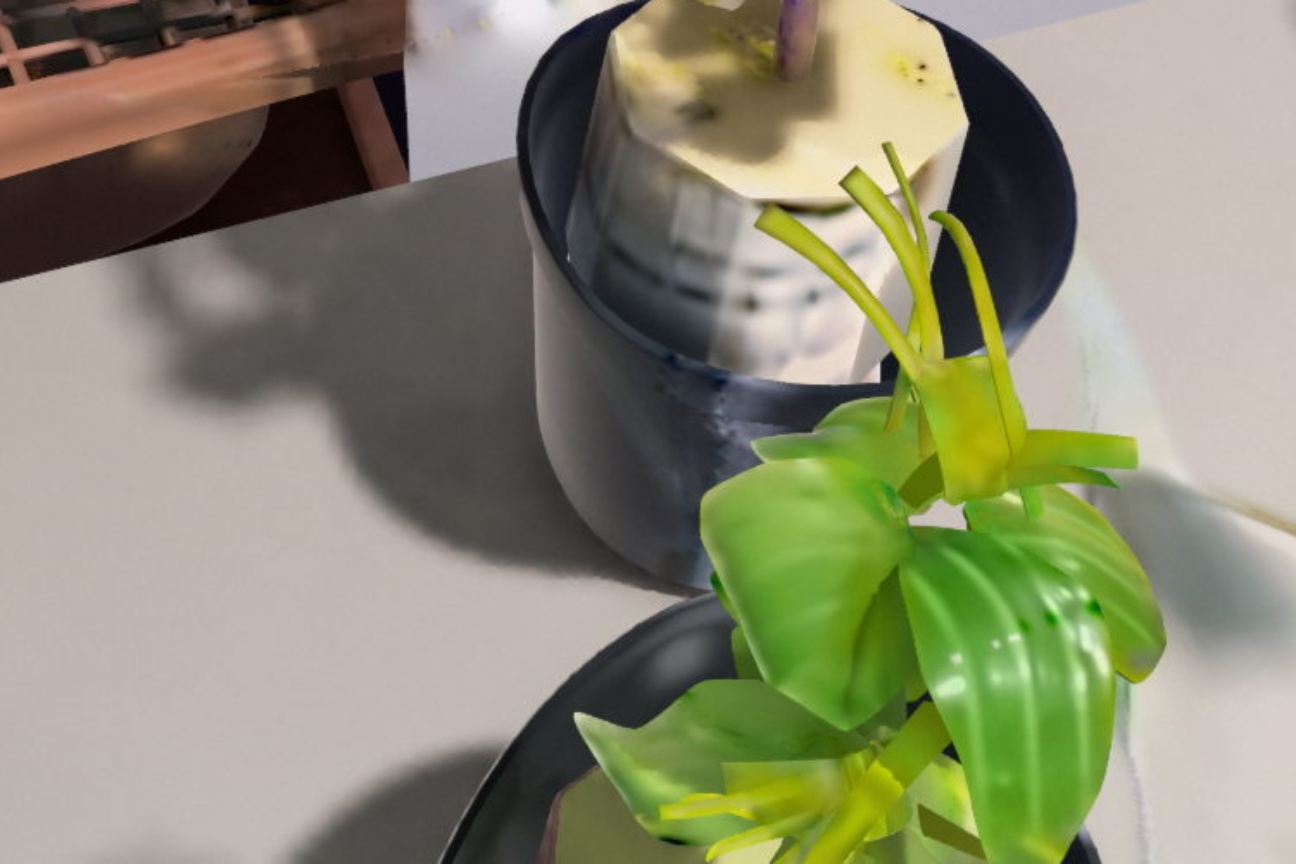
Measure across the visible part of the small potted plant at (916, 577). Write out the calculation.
Physical size ≈ 4.2 cm
Edges: (702, 499), (1155, 664)
Size in the image = √((1155 - 702)² + (664 - 499)²) = 482 px
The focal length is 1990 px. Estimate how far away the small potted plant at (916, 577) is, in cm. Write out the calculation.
Depth = focal length · physical size / size in the image = 1990 · 4.2 / 482 = 17.3 cm
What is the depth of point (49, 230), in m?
0.647
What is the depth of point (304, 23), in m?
0.534
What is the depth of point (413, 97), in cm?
50.8
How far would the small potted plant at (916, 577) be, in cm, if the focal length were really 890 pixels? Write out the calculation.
Depth = focal length · physical size / size in the image = 890 · 4.2 / 482 = 7.8 cm
